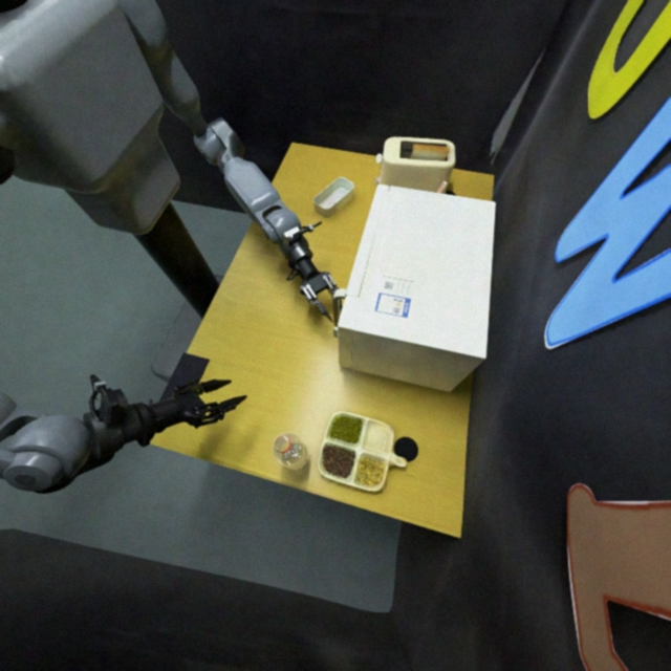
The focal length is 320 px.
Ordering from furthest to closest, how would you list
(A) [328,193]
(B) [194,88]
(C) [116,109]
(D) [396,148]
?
(A) [328,193]
(D) [396,148]
(B) [194,88]
(C) [116,109]

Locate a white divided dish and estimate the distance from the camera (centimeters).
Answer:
(377, 449), 79.0 centimeters

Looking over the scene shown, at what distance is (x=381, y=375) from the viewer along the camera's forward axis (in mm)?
856

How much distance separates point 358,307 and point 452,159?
0.669 metres

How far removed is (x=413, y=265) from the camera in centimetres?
71.9

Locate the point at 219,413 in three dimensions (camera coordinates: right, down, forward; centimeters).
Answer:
(-22.3, 15.0, 61.8)

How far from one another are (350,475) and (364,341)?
327 millimetres

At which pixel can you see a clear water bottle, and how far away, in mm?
(287, 451), 613 mm

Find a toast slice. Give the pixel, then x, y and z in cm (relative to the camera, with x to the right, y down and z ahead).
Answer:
(433, 155), at (30.4, -55.8, 99.8)

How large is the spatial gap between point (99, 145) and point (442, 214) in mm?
717

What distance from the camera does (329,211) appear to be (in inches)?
43.17

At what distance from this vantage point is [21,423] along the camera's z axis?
46.6cm

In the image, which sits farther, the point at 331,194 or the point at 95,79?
the point at 331,194

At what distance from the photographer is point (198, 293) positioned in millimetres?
1088

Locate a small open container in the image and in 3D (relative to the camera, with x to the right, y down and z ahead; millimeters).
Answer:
(338, 191), at (10, -529, 1179)

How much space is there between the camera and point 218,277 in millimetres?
1619

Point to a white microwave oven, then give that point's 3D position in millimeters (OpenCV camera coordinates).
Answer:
(428, 280), at (202, -120, 701)

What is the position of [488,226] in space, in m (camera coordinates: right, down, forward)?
(0.363, -0.258, 0.764)

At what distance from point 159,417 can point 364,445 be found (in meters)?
0.461

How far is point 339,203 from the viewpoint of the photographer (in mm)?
1113

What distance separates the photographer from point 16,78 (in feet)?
1.453

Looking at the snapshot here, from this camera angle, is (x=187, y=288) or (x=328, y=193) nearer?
(x=187, y=288)
